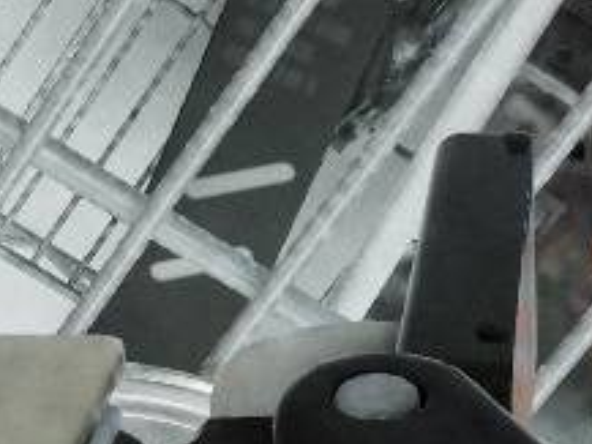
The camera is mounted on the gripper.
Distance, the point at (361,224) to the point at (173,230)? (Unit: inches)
32.0

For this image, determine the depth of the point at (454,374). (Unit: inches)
4.7

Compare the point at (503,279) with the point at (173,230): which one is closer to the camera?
point at (503,279)

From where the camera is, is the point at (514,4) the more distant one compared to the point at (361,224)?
no

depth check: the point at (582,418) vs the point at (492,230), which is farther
point at (582,418)

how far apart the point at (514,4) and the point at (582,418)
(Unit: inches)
9.2

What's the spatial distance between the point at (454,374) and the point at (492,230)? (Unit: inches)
0.9

